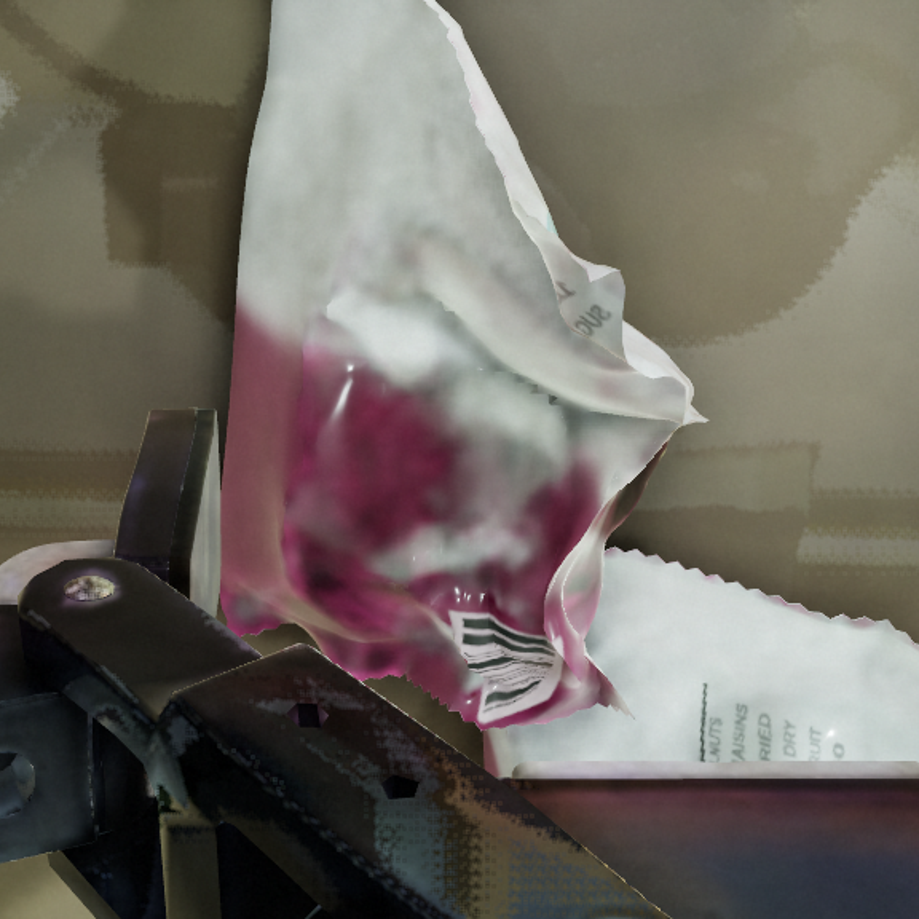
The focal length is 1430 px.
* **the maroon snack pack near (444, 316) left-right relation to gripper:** left
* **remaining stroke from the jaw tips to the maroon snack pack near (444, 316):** 0.010 m
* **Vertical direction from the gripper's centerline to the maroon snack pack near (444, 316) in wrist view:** up
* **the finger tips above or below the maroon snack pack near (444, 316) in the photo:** below
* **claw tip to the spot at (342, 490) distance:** 0.029 m
